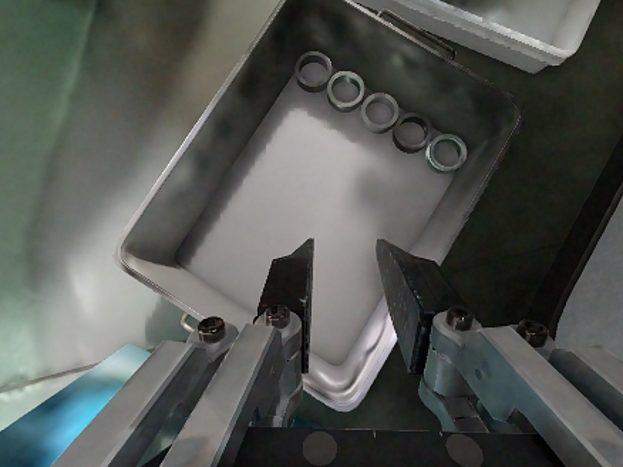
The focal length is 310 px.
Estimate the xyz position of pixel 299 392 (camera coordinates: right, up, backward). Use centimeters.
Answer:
(-0.3, -3.7, -7.0)

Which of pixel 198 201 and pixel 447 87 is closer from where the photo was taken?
pixel 447 87

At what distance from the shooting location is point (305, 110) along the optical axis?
46.7 cm

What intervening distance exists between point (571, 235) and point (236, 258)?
1.396ft

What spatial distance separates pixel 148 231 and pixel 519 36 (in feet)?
1.722

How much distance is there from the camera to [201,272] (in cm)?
43.7

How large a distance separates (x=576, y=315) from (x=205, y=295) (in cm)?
40.8

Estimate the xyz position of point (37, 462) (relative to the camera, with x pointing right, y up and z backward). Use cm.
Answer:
(-20.7, -17.3, -22.9)

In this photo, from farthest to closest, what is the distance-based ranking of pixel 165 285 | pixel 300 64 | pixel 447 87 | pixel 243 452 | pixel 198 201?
pixel 300 64 > pixel 198 201 > pixel 447 87 > pixel 165 285 > pixel 243 452

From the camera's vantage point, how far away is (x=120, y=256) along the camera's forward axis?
335 mm

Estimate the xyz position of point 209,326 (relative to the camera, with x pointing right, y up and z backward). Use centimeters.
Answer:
(-2.1, -1.9, -6.2)

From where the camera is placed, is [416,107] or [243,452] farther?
[416,107]

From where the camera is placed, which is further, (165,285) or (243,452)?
(165,285)

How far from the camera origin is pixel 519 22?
1.566 ft

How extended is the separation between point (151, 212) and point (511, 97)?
418mm

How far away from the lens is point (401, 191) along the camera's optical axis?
0.446 m

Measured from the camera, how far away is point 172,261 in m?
0.434

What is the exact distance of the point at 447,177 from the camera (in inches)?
17.60

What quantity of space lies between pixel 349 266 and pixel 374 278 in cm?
3.9

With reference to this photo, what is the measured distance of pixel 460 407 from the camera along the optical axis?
6.4 centimetres

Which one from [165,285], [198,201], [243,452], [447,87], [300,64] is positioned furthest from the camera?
[300,64]

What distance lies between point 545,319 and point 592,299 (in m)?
0.052

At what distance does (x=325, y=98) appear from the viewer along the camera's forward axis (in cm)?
46.9
